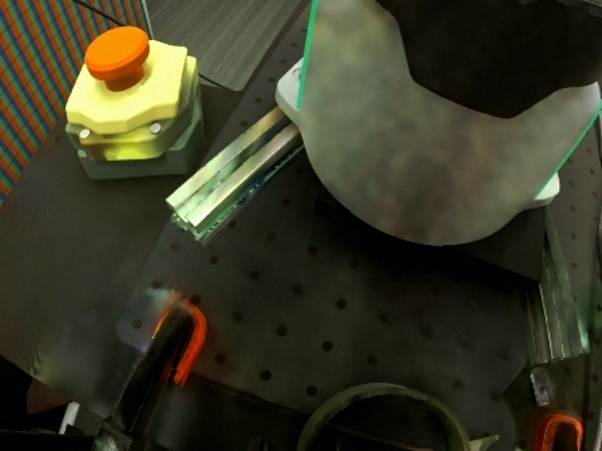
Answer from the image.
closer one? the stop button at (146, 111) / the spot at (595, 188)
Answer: the stop button at (146, 111)
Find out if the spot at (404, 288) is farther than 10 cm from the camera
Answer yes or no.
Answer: yes
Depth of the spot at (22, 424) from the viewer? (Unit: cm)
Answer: 77.8 cm
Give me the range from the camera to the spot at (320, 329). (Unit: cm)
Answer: 21.2 cm
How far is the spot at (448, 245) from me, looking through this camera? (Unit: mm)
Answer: 201 mm
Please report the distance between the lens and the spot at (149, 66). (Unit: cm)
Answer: 23.8 cm
